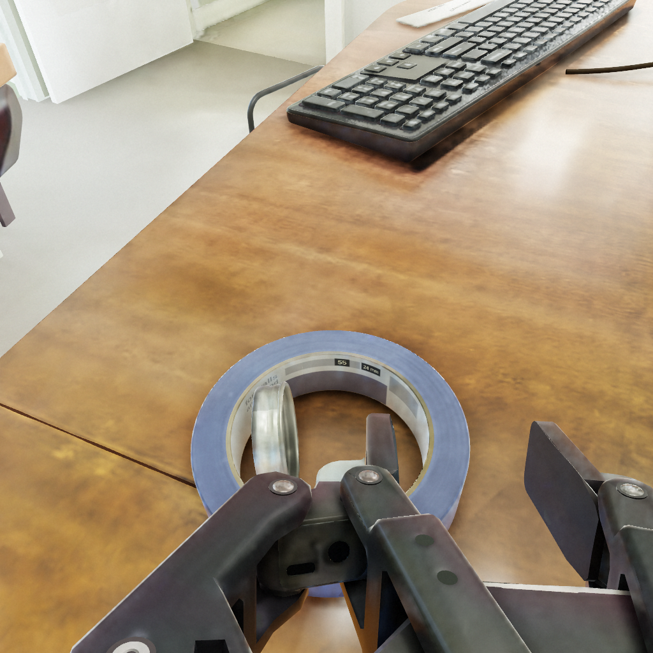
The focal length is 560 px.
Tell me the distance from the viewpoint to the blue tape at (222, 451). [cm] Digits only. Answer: 21.4
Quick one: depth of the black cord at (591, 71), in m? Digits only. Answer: 0.515
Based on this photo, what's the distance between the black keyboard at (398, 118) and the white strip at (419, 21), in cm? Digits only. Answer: 28.5
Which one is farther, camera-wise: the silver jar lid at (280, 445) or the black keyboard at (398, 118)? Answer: black keyboard
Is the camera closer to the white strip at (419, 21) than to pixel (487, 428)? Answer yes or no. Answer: No.
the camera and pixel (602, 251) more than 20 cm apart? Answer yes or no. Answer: Yes.
